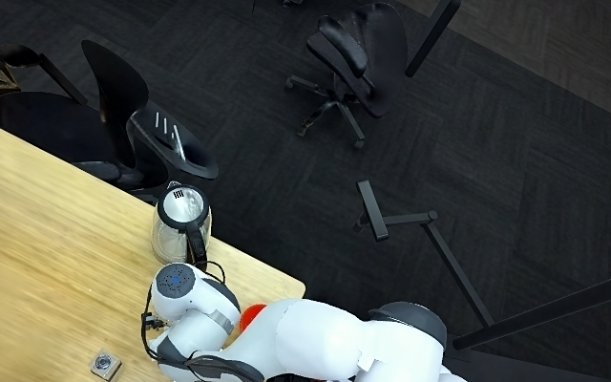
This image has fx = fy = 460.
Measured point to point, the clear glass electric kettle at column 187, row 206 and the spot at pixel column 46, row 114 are 0.99 m apart.
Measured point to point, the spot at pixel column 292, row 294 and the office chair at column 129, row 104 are 0.84 m apart.
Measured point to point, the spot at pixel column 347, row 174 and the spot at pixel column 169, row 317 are 1.75 m apart.
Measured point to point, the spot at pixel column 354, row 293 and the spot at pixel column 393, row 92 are 1.01 m apart.
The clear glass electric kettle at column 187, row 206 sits 1.09 m from the camera.
